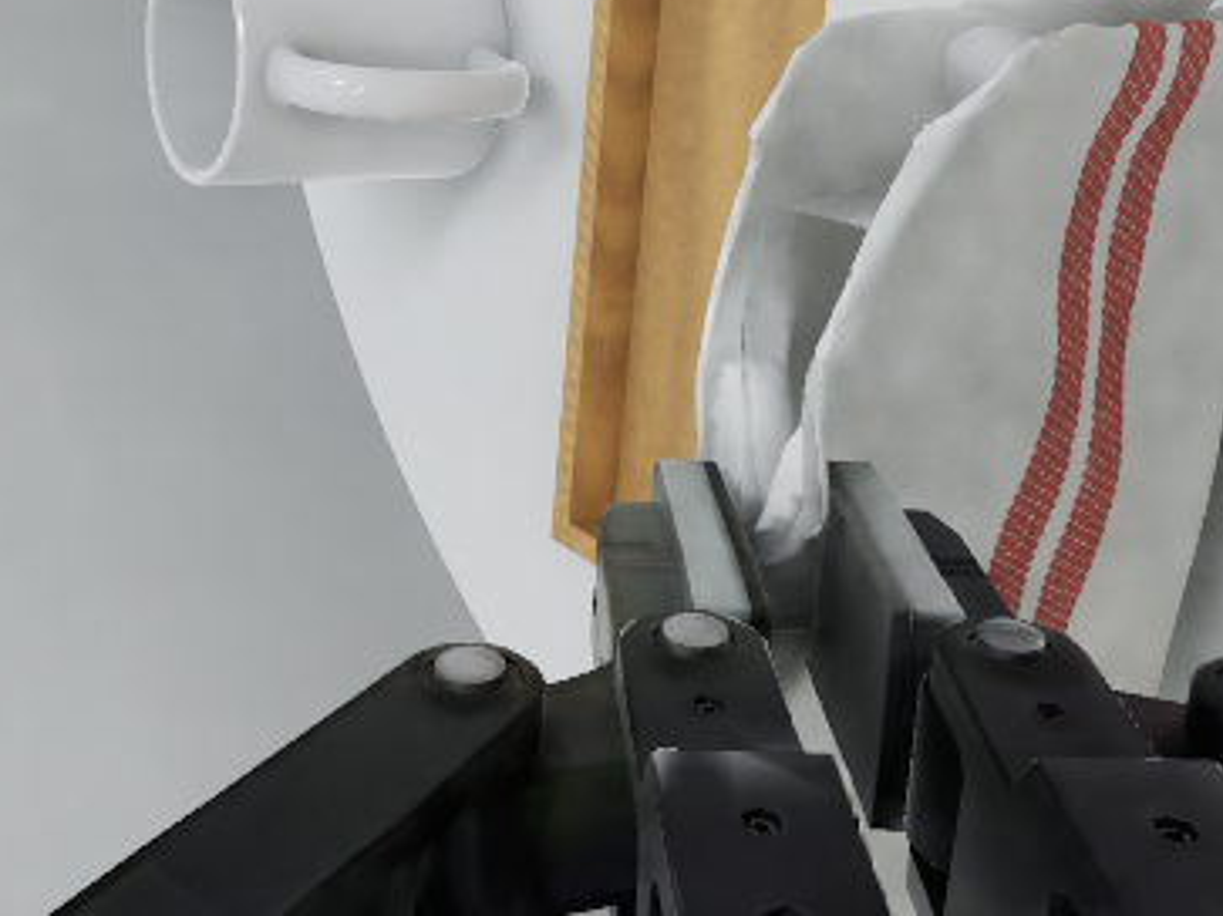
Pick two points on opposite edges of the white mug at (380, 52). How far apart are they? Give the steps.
Physical size ≈ 12.3 cm
Edges: (145, 52), (511, 52)
Size in pixels = 511 − 145 = 366 px
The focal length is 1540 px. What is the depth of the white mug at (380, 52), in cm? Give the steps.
Distance = focal length × physical size / size in pixels = 1540 × 12.3 / 366 = 51.8 cm
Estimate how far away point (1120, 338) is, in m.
0.232
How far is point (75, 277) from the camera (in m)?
0.905
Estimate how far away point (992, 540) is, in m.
0.226
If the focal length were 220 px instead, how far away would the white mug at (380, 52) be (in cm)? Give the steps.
Distance = focal length × physical size / size in pixels = 220 × 12.3 / 366 = 7.4 cm
